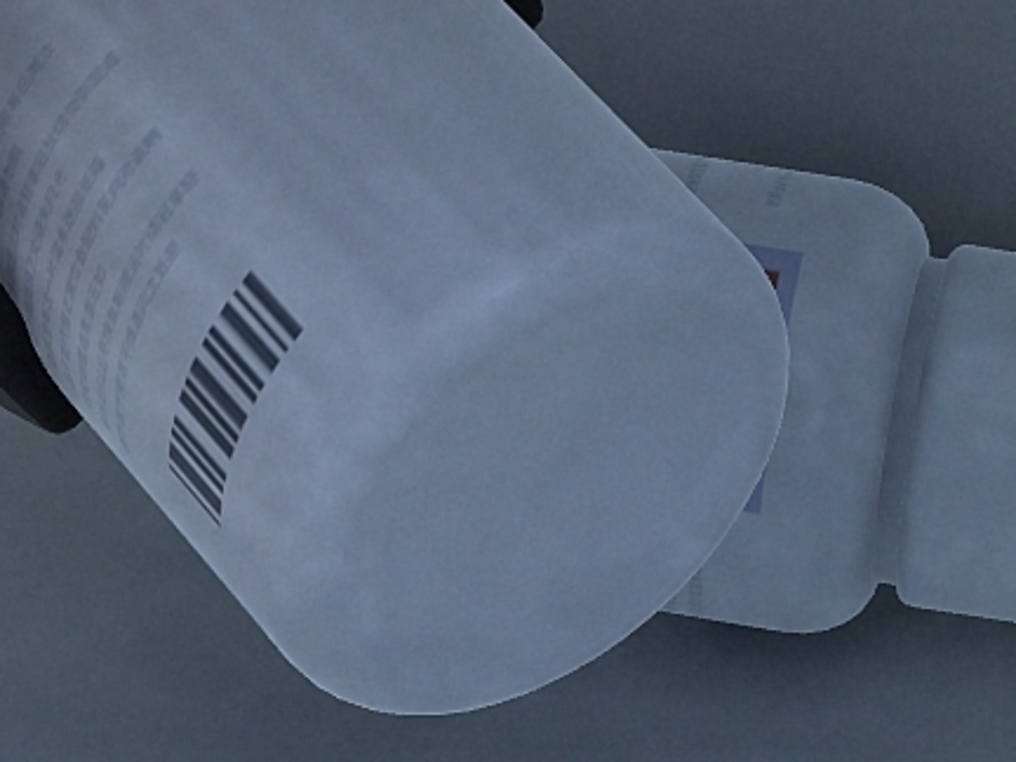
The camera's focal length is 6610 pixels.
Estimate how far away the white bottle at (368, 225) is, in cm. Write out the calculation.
True size ≈ 4.9 cm
Edges: (124, 465), (550, 47)
Apparent size = √((550 − 124)² + (465 − 47)²) = 597 px
Depth = focal length × true size / apparent size = 6610 × 4.9 / 597 = 54.3 cm
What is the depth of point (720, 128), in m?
0.749
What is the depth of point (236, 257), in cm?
52.6
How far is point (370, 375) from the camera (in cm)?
51.4
